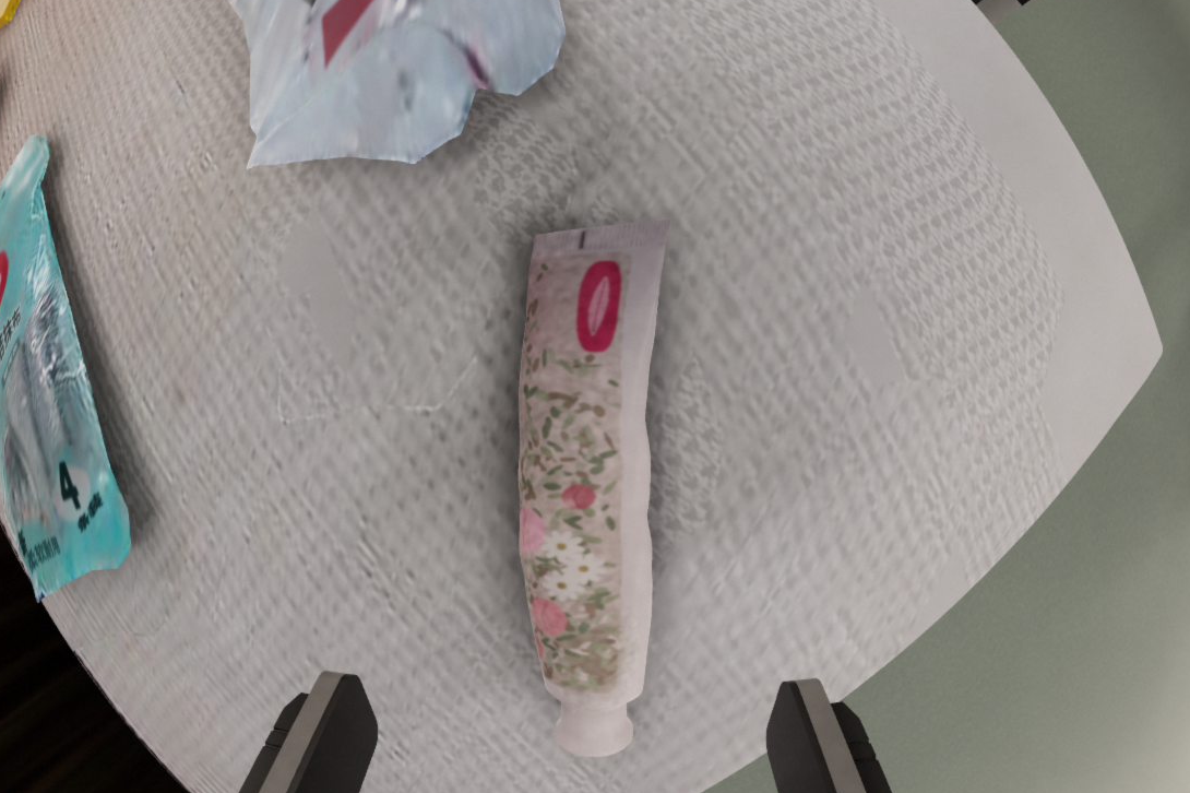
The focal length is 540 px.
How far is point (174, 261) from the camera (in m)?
0.174
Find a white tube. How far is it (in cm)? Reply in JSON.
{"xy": [610, 569], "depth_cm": 17.3}
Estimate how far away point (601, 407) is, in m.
0.168
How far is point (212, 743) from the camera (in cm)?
21.9
